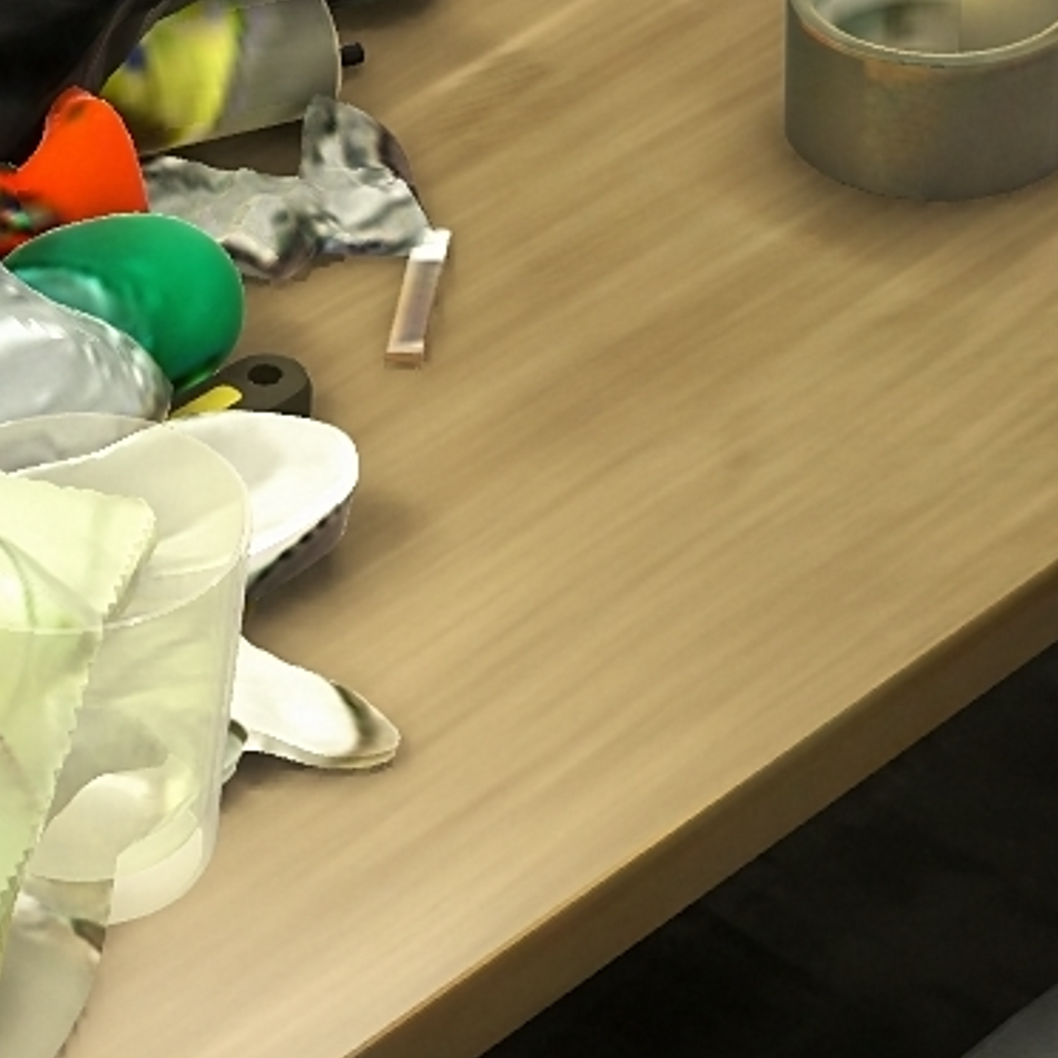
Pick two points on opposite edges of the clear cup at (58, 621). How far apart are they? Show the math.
Actual size ≈ 12.0 cm
Endpoints: (29, 895), (81, 412)
Size in the image = sqrt((81 - 29)^2 + (895 - 412)^2) = 486 px
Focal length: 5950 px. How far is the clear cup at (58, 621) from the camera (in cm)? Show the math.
Distance = focal length * actual size / size in the image = 5950 * 12.0 / 486 = 146.9 cm
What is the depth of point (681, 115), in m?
1.770
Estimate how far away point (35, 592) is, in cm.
149.9
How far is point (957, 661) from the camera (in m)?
1.575
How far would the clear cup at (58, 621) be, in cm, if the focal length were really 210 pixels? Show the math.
Distance = focal length * actual size / size in the image = 210 * 12.0 / 486 = 5.2 cm
